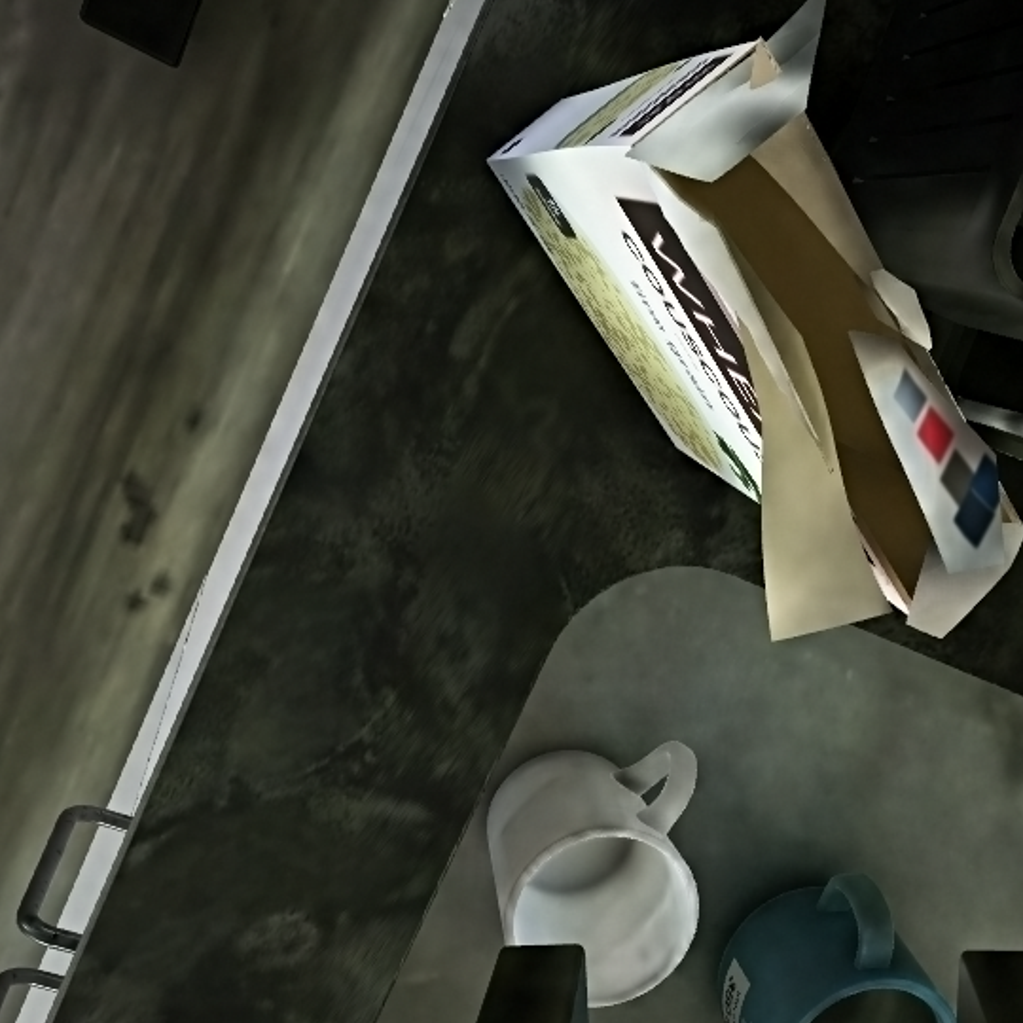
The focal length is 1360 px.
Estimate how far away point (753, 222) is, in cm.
27.0
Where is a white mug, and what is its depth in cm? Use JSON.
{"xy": [582, 879], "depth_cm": 57.8}
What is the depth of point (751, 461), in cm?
29.8
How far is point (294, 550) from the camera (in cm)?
37.3
